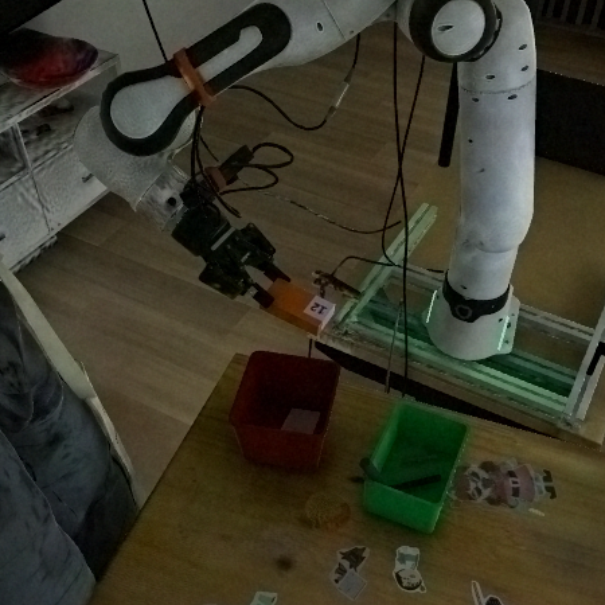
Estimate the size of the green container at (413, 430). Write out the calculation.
Actual span ≈ 15.5 cm
Edge pixels: (391, 520), (432, 411)
Span in the image = √((432 − 391)² + (520 − 411)²) = 116 px
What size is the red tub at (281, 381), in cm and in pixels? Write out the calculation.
Actual span ≈ 15.4 cm
Edge pixels: (269, 463), (293, 354)
Span in the image = √((293 − 269)² + (463 − 354)²) = 112 px
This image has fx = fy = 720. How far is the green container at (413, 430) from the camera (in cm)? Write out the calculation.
Distance from the camera = focal length × actual span / span in the image = 720 × 15.5 / 116 = 96.2 cm
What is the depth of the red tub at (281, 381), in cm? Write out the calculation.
Distance from the camera = focal length × actual span / span in the image = 720 × 15.4 / 112 = 99.0 cm
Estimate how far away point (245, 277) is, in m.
1.00
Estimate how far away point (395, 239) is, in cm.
162.8
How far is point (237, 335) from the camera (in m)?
2.48
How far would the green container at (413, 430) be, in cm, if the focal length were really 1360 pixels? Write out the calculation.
Distance from the camera = focal length × actual span / span in the image = 1360 × 15.5 / 116 = 181.7 cm
